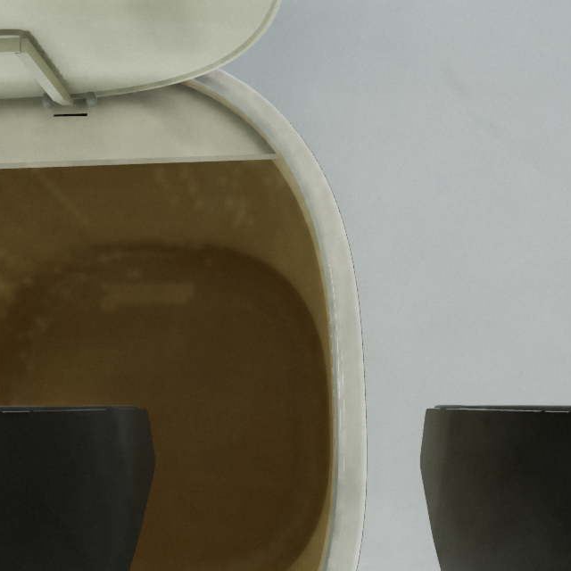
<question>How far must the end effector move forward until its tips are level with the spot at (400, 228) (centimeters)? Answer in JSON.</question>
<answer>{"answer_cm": 16.5}</answer>
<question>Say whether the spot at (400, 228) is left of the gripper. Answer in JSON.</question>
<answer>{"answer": false}</answer>
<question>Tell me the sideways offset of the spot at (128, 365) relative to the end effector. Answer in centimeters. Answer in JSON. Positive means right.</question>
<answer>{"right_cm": -6.2}</answer>
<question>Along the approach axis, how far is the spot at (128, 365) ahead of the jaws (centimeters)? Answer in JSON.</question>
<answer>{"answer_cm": 13.0}</answer>
